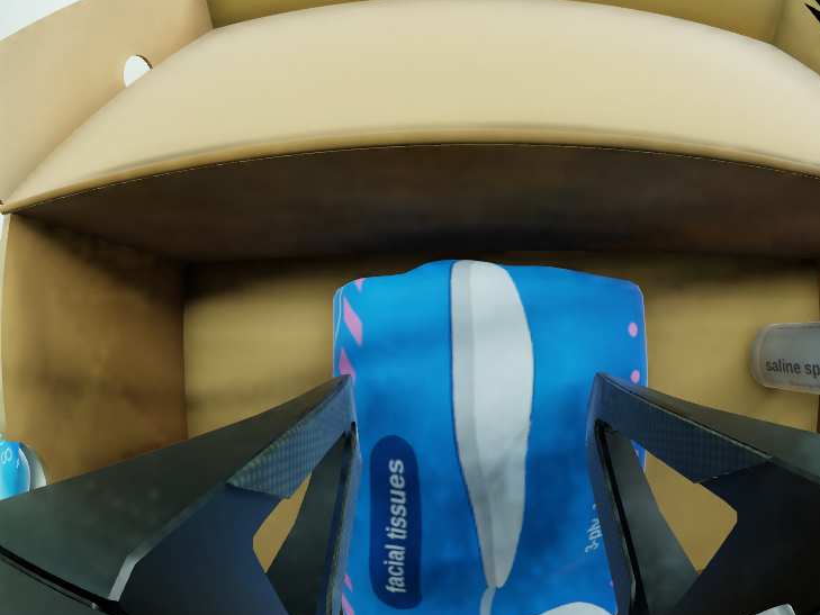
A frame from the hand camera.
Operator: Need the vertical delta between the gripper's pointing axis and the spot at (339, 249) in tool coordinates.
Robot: Up: 0.8 inches.
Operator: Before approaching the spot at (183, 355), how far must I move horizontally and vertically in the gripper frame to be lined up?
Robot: Left: 4.4 inches, down: 0.8 inches.
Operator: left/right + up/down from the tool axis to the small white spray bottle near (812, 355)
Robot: Right: 4.8 inches, up: 0.1 inches.
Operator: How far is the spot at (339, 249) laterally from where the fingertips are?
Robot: Left: 1.6 inches.
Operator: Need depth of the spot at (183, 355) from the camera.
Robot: 6.1 inches.
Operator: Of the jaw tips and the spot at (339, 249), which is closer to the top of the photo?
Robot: The spot at (339, 249).
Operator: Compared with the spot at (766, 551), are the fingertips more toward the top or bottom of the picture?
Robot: Top.
